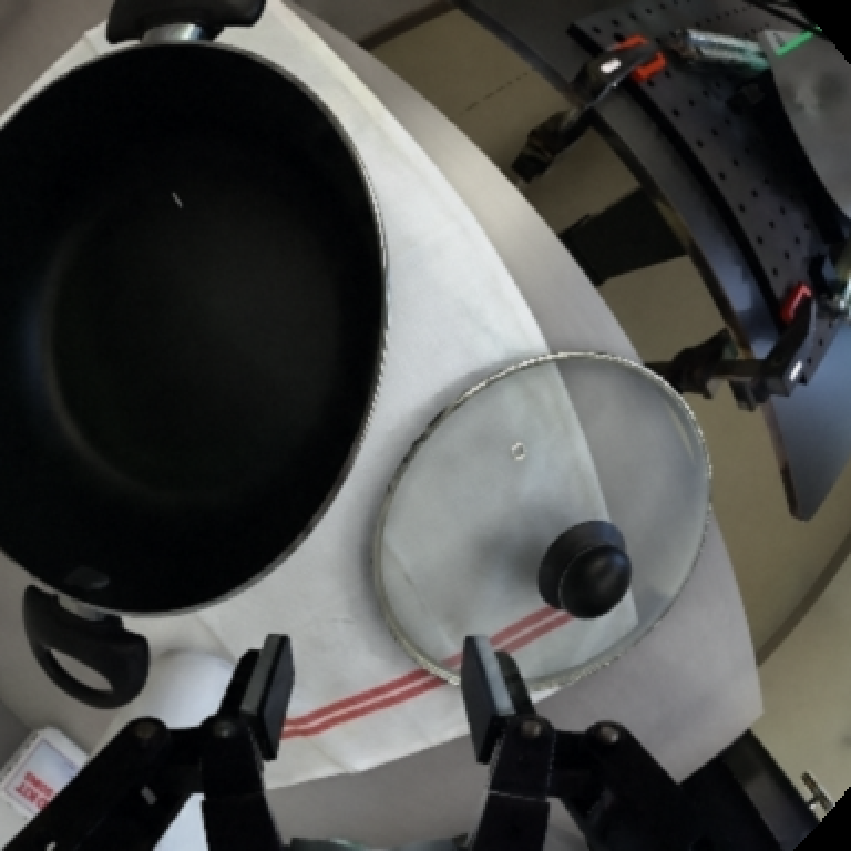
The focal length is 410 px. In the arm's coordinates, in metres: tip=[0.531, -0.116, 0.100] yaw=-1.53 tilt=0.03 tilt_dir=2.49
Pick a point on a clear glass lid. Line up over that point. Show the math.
Clear glass lid: pixel (588, 521)
Spot straight below the gripper: (376, 524)
Gap right in the picture ≈ 0.118 m
Gap up in the picture ≈ 0.005 m
Picture right, in the arm's axes = (cos(yaw), sin(yaw)) = (cos(-1.53), sin(-1.53)) = (0.041, -0.999)
Picture up, in the arm's axes = (-sin(yaw), cos(yaw)) = (0.999, 0.041)
Move = gap right * picture right + gap up * picture up = 0.118 * (0.041, -0.999) + 0.005 * (0.999, 0.041) = (0.010, -0.118) m
New position = tip + move = (0.531, -0.116) + (0.010, -0.118) = (0.541, -0.234) m
Length of the move = sqrt(0.010^2 + (-0.118)^2) = 0.118 m
Lined up already (within 0.02 m)? 0.118 >= 0.02, so no
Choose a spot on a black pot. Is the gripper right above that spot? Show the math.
Black pot: pixel (255, 353)
Spot straight below the gripper: (376, 524)
Gap right in the picture ≈ -0.066 m
Gap up in the picture ≈ 0.095 m
Picture right, in the arm's axes = (cos(yaw), sin(yaw)) = (cos(-1.53), sin(-1.53)) = (0.041, -0.999)
Picture up, in the arm's axes = (-sin(yaw), cos(yaw)) = (0.999, 0.041)
Move = gap right * picture right + gap up * picture up = -0.066 * (0.041, -0.999) + 0.095 * (0.999, 0.041) = (0.092, 0.070) m
New position = tip + move = (0.531, -0.116) + (0.092, 0.070) = (0.623, -0.046) m
Length of the move = sqrt(0.092^2 + 0.070^2) = 0.116 m
Lined up (within 0.02 m)? 0.116 >= 0.02, so no
